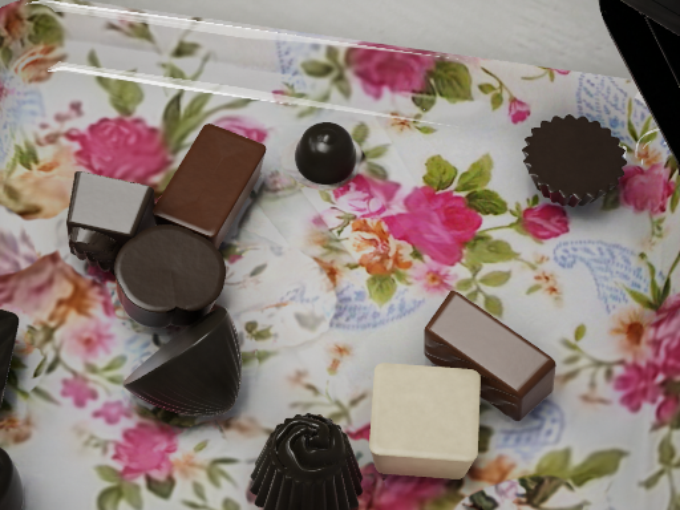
The dark round chocolate at (334, 477) is at a depth of 0.558 m.
The real width of the square cream chocolate at (416, 409) is roughly 0.028 m.
